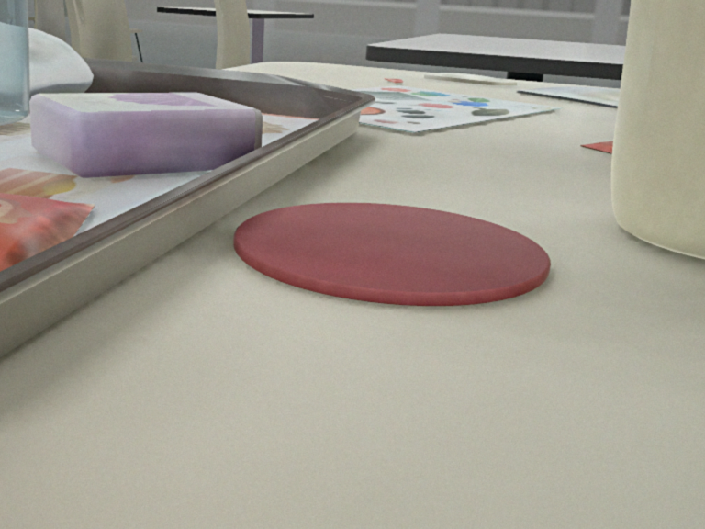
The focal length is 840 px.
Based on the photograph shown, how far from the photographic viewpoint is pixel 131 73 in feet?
1.632

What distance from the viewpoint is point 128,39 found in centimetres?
184.3

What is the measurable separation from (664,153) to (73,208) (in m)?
0.175

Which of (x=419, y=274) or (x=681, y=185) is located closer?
(x=419, y=274)

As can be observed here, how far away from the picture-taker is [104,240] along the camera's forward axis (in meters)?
0.171

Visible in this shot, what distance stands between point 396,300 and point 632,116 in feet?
0.382

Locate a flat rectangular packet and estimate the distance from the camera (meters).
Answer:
(598, 94), 0.694 meters

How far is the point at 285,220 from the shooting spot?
254 millimetres

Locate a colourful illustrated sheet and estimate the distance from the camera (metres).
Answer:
[390, 111], 0.538 metres

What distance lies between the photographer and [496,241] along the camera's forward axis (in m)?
0.250

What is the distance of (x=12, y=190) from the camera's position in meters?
0.259

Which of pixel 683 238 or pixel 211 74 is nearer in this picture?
pixel 683 238

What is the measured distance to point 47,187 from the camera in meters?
0.266

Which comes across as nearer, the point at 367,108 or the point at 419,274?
the point at 419,274

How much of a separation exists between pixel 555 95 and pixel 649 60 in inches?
18.04

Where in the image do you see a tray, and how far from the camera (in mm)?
[97,258], 181 mm

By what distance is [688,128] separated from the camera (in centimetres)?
24.8

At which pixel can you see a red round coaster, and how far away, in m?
(435, 242), 0.243 m

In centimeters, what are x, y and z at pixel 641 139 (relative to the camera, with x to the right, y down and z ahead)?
(8.9, -3.9, 26.3)

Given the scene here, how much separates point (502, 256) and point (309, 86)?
0.270 m

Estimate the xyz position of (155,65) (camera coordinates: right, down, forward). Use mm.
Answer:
(-122, -123, 513)
